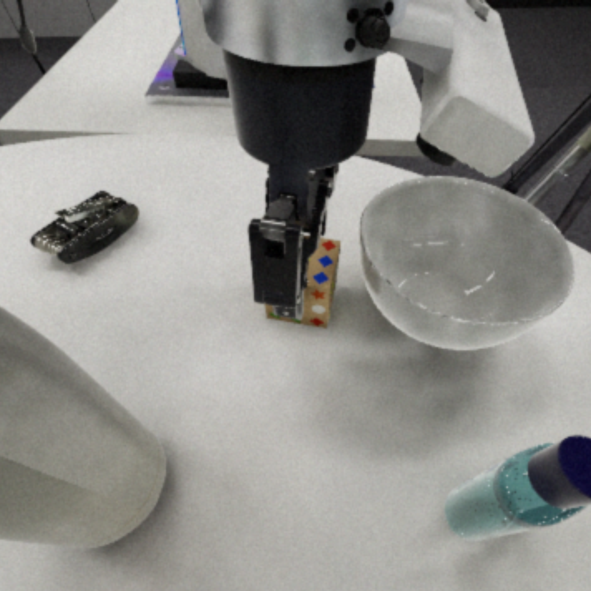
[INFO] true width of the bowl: 6 inches
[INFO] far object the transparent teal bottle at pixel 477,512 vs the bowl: The bowl
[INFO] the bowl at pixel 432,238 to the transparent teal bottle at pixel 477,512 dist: 9 inches
